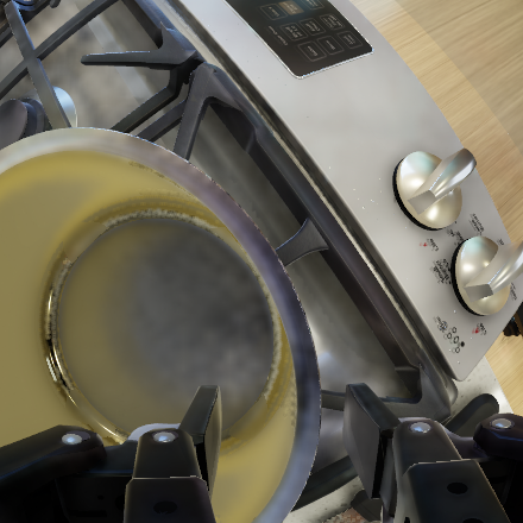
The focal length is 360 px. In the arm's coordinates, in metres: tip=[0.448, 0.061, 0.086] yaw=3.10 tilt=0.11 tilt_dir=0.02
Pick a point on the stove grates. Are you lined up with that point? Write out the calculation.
Stove grates: at (358, 275)
Going straight down, the gripper lands at: (285, 356)
Offset right in the picture ≈ 0.040 m
Offset up in the picture ≈ 0.043 m
Picture right, in the arm's axes = (cos(yaw), sin(yaw)) = (cos(3.10), sin(3.10)) = (-0.999, 0.042)
Picture up, in the arm's axes = (-sin(yaw), cos(yaw)) = (-0.042, -0.999)
Move = offset right × picture right + offset up × picture up = 0.040 × (-0.999, 0.042) + 0.043 × (-0.042, -0.999) = (-0.042, -0.041) m
Target = tip + move = (0.448, 0.061) + (-0.042, -0.041) = (0.406, 0.020) m
Distance to move = √((-0.042)² + (-0.041)²) = 0.059 m
Lined up (within 0.02 m)? 0.059 ≥ 0.02, so no
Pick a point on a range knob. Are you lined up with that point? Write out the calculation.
Range knob: at (414, 183)
Going straight down, the gripper lands at: (285, 356)
Offset right in the picture ≈ 0.079 m
Offset up in the picture ≈ 0.097 m
Picture right, in the arm's axes = (cos(yaw), sin(yaw)) = (cos(3.10), sin(3.10)) = (-0.999, 0.042)
Picture up, in the arm's axes = (-sin(yaw), cos(yaw)) = (-0.042, -0.999)
Move = offset right × picture right + offset up × picture up = 0.079 × (-0.999, 0.042) + 0.097 × (-0.042, -0.999) = (-0.083, -0.094) m
Target = tip + move = (0.448, 0.061) + (-0.083, -0.094) = (0.365, -0.033) m
Distance to move = √((-0.083)² + (-0.094)²) = 0.125 m
Lined up (within 0.02 m)? 0.125 ≥ 0.02, so no
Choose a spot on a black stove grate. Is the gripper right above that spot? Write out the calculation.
Black stove grate: at (178, 56)
Going straight down, the gripper lands at: (285, 356)
Offset right in the picture ≈ -0.069 m
Offset up in the picture ≈ 0.183 m
Picture right, in the arm's axes = (cos(yaw), sin(yaw)) = (cos(3.10), sin(3.10)) = (-0.999, 0.042)
Picture up, in the arm's axes = (-sin(yaw), cos(yaw)) = (-0.042, -0.999)
Move = offset right × picture right + offset up × picture up = -0.069 × (-0.999, 0.042) + 0.183 × (-0.042, -0.999) = (0.061, -0.186) m
Target = tip + move = (0.448, 0.061) + (0.061, -0.186) = (0.509, -0.125) m
Distance to move = √(0.061² + (-0.186)²) = 0.196 m
Lined up (within 0.02 m)? 0.196 ≥ 0.02, so no
